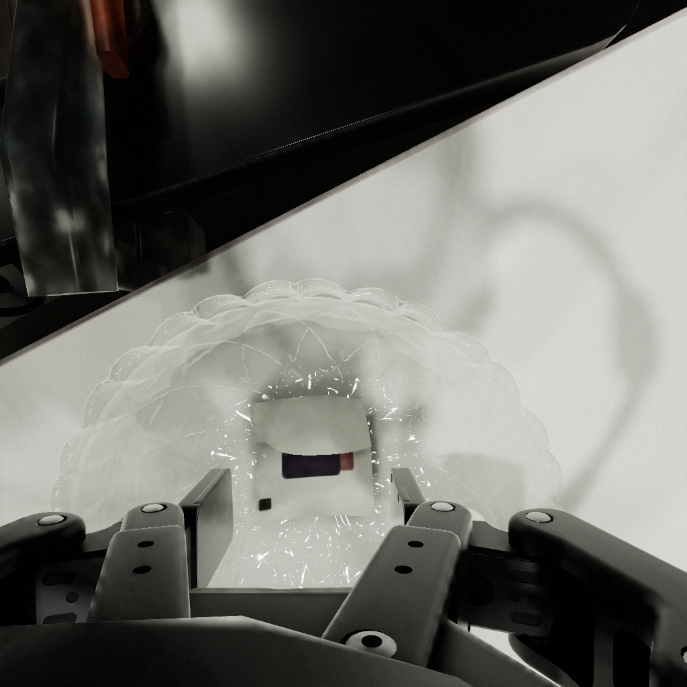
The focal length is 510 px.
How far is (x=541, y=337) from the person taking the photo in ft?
0.576

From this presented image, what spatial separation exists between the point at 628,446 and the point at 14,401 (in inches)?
8.39

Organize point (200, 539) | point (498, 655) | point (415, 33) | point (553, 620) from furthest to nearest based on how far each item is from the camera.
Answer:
1. point (415, 33)
2. point (200, 539)
3. point (553, 620)
4. point (498, 655)

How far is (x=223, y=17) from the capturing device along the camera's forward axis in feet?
0.543

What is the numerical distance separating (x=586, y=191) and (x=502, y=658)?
0.157 meters

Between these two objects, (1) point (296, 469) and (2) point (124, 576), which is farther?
(1) point (296, 469)

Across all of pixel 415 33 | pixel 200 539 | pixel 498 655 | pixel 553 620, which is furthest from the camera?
pixel 415 33

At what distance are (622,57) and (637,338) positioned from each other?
0.096 meters

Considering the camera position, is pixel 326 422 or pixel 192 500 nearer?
pixel 192 500

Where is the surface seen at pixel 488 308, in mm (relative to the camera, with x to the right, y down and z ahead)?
(50, -12, 175)

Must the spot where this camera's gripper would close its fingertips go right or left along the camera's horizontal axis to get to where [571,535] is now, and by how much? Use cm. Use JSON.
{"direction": "right", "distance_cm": 5.1}

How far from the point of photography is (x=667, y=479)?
17.7 centimetres

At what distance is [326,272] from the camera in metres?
0.175

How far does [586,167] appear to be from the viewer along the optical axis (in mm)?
174

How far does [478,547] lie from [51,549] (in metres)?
0.081

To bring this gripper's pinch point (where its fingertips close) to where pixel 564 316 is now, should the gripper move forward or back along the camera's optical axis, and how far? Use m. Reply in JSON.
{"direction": "forward", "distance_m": 0.020}

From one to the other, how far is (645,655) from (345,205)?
14.3 centimetres

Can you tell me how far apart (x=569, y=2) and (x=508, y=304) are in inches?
3.92

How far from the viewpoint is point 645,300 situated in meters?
0.175

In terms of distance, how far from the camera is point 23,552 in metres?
0.091

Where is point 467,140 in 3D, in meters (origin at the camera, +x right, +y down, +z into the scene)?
(0.042, -0.069, 0.174)

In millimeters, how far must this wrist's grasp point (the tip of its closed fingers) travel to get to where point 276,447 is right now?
22

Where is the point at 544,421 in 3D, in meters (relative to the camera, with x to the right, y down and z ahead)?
(0.070, 0.027, 0.176)

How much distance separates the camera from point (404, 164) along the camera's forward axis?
0.174 meters

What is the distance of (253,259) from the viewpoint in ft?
0.574

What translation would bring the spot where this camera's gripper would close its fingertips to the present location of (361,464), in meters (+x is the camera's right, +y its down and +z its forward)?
(0.016, -0.007, 0.015)

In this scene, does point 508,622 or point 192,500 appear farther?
point 192,500
